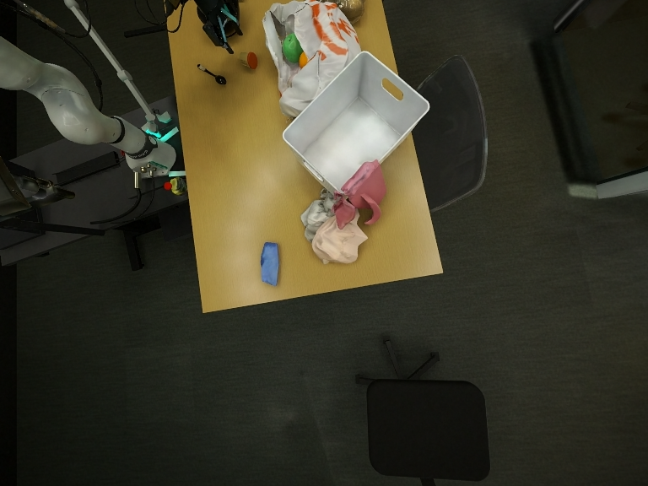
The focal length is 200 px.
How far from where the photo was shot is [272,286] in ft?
2.495

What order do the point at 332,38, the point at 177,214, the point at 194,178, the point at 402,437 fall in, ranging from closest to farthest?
1. the point at 332,38
2. the point at 194,178
3. the point at 402,437
4. the point at 177,214

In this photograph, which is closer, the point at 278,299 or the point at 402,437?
the point at 278,299

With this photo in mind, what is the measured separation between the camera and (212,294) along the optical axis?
0.781 m

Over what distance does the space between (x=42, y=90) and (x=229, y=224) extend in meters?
0.619

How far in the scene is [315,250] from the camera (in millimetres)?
707

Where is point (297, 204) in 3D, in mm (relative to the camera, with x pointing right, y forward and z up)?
(-103, 772, 148)

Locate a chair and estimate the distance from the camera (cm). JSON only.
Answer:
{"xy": [406, 419], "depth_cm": 100.0}

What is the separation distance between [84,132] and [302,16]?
79.3cm

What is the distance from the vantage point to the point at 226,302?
0.773m

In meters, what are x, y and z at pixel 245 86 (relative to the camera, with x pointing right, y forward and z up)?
(-0.326, 0.826, 0.646)

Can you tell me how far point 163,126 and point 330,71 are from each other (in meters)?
0.896

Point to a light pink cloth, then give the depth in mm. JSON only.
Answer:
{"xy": [334, 245], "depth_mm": 685}

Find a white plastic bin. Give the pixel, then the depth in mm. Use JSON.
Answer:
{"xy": [355, 117], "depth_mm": 772}

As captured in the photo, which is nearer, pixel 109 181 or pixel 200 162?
pixel 200 162

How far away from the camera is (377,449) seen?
1.003 m

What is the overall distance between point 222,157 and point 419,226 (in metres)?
0.819

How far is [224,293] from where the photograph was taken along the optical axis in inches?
30.55

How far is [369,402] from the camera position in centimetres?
102.2

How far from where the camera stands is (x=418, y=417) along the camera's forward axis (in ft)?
3.266
